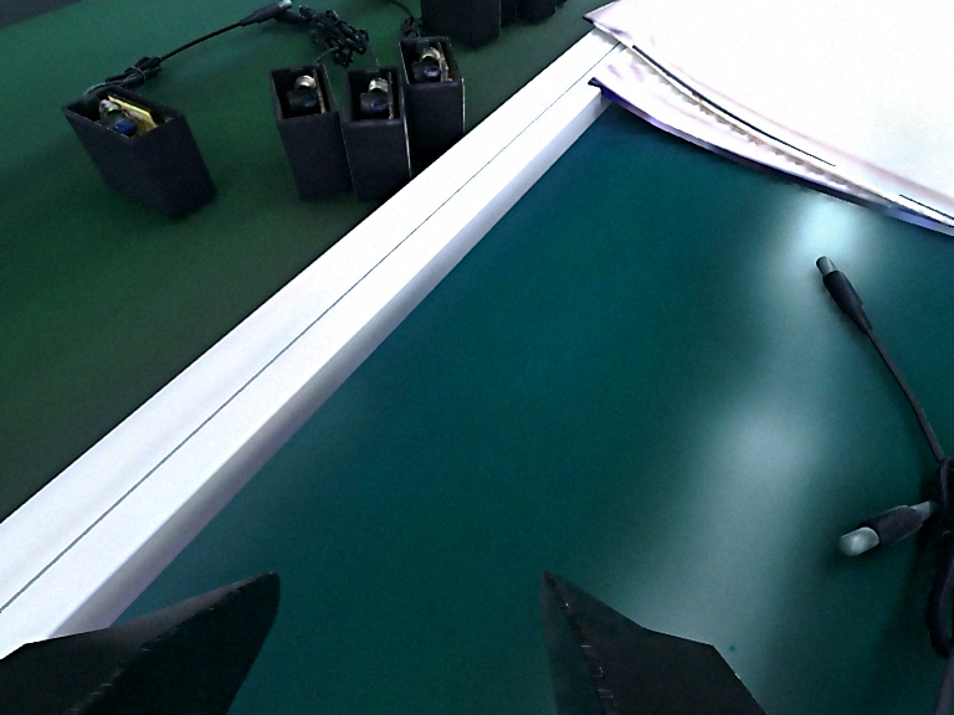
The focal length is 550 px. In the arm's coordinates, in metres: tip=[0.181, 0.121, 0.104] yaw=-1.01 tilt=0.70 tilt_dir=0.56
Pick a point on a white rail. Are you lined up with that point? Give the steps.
White rail: at (50, 579)
Going straight down, the gripper lands at: (435, 666)
Gap right in the picture ≈ -0.095 m
Gap up in the picture ≈ 0.016 m
Picture right, in the arm's axes = (cos(yaw), sin(yaw)) = (cos(-1.01), sin(-1.01)) = (0.532, -0.847)
Picture up, in the arm's axes = (-sin(yaw), cos(yaw)) = (0.847, 0.532)
Move = gap right × picture right + gap up × picture up = -0.095 × (0.532, -0.847) + 0.016 × (0.847, 0.532) = (-0.037, 0.089) m
Target = tip + move = (0.181, 0.121) + (-0.037, 0.089) = (0.144, 0.210) m
Length of the move = √((-0.037)² + 0.089²) = 0.096 m
Lined up (within 0.02 m)? 0.096 ≥ 0.02, so no
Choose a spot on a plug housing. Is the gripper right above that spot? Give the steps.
Plug housing: at (158, 161)
Going straight down, the gripper lands at: (435, 666)
Gap right in the picture ≈ -0.122 m
Gap up in the picture ≈ 0.180 m
Picture right, in the arm's axes = (cos(yaw), sin(yaw)) = (cos(-1.01), sin(-1.01)) = (0.532, -0.847)
Picture up, in the arm's axes = (-sin(yaw), cos(yaw)) = (0.847, 0.532)
Move = gap right × picture right + gap up × picture up = -0.122 × (0.532, -0.847) + 0.180 × (0.847, 0.532) = (0.088, 0.199) m
Target = tip + move = (0.181, 0.121) + (0.088, 0.199) = (0.269, 0.320) m
Length of the move = √(0.088² + 0.199²) = 0.218 m
Lined up (within 0.02 m)? 0.218 ≥ 0.02, so no
